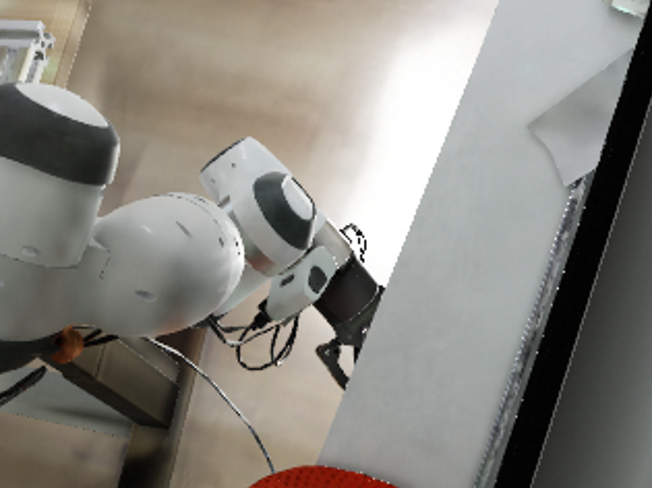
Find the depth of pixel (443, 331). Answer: approx. 45.8 in
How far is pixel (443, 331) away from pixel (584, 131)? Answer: approx. 10.4 in
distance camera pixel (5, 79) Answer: approx. 49.0 in
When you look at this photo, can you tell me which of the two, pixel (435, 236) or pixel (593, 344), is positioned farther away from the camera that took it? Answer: pixel (435, 236)
